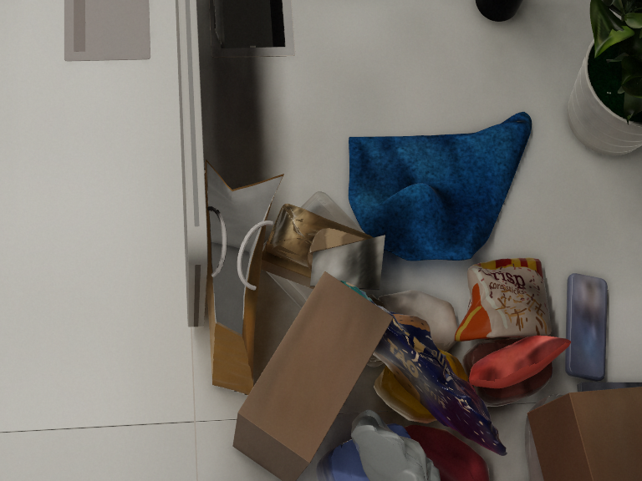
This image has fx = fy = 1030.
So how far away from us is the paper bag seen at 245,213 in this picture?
1.20m
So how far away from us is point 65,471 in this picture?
1.24m
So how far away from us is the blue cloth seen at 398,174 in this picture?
1.40m
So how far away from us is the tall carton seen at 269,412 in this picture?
1.04m
